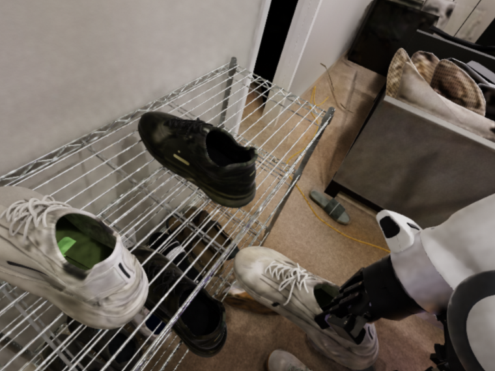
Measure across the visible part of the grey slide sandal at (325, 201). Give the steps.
True size ≈ 29.3 cm
Edge pixels: (312, 189), (349, 223)
Size in pixels = sqrt((349 - 312)^2 + (223 - 189)^2) = 50 px
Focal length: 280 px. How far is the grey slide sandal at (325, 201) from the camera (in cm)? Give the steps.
Depth = focal length * true size / size in pixels = 280 * 29.3 / 50 = 164.1 cm
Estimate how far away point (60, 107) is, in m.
0.535
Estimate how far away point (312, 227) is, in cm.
159.6
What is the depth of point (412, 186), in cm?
145.7
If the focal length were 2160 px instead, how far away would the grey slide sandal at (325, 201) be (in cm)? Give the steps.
Depth = focal length * true size / size in pixels = 2160 * 29.3 / 50 = 1265.8 cm
